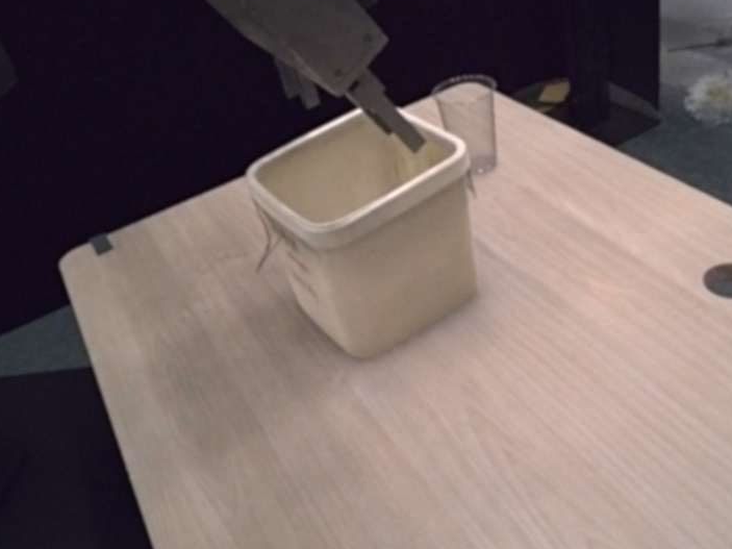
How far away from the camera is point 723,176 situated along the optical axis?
72.47 inches

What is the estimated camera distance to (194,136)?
197.5 centimetres

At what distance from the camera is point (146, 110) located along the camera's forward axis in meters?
1.91

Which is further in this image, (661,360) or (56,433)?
(56,433)

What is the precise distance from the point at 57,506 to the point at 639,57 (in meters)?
1.67

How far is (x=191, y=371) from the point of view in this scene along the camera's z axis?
73.7cm

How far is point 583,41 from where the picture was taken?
2.00 meters

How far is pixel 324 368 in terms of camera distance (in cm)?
69.8

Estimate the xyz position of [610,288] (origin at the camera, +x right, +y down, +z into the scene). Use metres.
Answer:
(0.220, 0.012, 0.695)

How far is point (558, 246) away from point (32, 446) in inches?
32.10

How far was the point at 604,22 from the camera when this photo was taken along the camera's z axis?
2.00 m

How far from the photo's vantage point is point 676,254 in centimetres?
71.0

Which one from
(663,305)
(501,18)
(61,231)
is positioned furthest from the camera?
(501,18)

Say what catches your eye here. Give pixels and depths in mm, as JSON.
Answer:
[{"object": "clear plastic cup", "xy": [472, 97], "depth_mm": 898}, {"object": "cream square bin", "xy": [388, 272], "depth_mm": 652}]

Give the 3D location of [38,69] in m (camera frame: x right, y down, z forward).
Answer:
(-0.712, -0.447, 1.748)

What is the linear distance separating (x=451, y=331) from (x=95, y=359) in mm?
353

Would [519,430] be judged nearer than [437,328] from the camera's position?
Yes

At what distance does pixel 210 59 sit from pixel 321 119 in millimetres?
301
